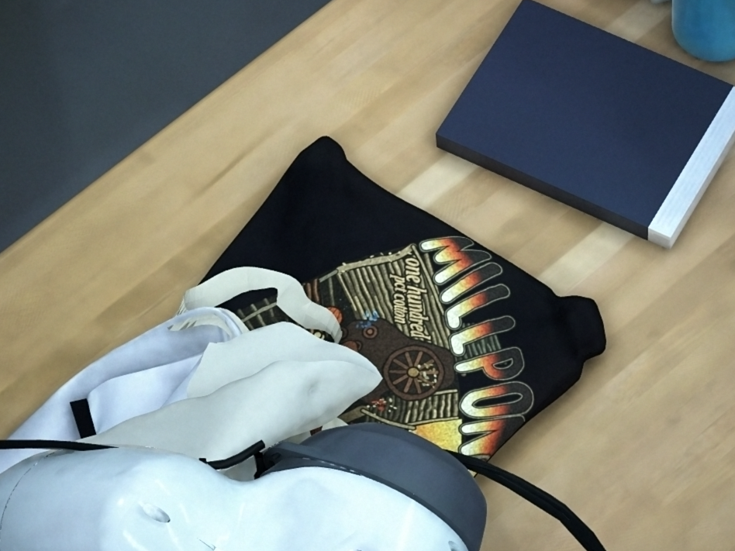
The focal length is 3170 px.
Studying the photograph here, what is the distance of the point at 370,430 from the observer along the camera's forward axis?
1.620 meters

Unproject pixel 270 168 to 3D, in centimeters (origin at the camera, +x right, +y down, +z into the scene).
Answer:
(-7.7, -8.5, 252.1)

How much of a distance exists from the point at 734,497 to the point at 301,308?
35.4 cm

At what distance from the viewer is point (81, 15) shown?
12.655 feet

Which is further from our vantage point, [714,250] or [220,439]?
[714,250]

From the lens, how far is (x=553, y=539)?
2.341 metres

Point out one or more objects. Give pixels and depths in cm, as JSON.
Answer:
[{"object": "dark blue flat box", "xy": [605, 119], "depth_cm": 250.0}]

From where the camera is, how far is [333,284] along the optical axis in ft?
7.889

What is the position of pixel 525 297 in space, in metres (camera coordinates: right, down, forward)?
(0.119, 0.017, 2.383)

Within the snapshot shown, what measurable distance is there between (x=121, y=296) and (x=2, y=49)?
1.420m

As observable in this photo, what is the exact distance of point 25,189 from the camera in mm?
3733

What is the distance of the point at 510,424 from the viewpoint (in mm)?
2337

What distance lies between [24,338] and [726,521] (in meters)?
0.560

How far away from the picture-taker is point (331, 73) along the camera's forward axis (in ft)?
8.412

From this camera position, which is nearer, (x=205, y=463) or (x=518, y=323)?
(x=205, y=463)

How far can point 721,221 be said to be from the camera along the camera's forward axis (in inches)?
97.24

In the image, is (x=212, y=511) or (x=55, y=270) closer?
(x=212, y=511)

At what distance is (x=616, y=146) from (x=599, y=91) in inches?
2.14
